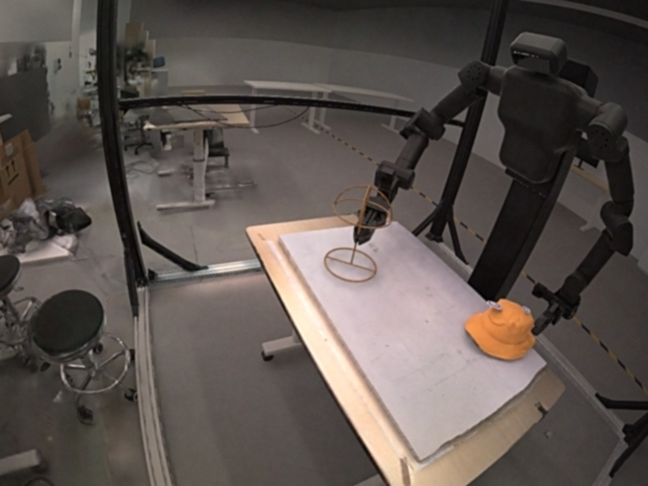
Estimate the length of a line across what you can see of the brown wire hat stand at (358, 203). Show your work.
Real size ≈ 14.4 cm
Endpoints: (343, 190), (384, 227)
Size in pixels = √((384 - 343)² + (227 - 190)²) = 55 px
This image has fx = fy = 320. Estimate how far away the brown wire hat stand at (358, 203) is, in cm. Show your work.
Distance from the camera = focal length × real size / size in pixels = 320 × 14.4 / 55 = 83.8 cm
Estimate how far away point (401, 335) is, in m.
0.75
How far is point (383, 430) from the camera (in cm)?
54.7
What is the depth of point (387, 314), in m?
0.80
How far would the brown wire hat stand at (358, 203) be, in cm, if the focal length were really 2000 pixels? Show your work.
Distance from the camera = focal length × real size / size in pixels = 2000 × 14.4 / 55 = 523.6 cm
